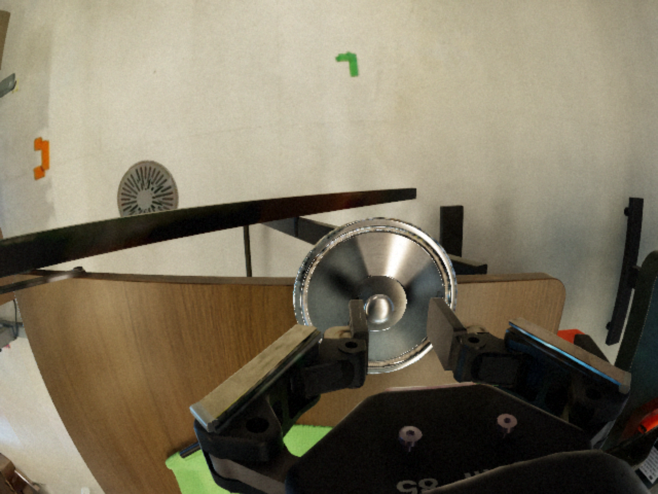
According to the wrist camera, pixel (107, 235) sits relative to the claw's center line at 0.028 meters up.
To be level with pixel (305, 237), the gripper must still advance 0.289 meters.
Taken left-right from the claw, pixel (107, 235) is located 0.243 meters to the left.
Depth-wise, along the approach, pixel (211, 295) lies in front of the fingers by 0.017 meters.
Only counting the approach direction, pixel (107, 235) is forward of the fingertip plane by 0.084 meters.
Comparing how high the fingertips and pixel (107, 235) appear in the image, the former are lower.
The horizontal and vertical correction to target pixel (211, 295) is 0.107 meters to the left and 0.003 meters up.
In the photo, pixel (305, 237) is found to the left of the gripper.
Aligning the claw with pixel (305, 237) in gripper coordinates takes 0.078 meters to the left and 0.016 meters down.
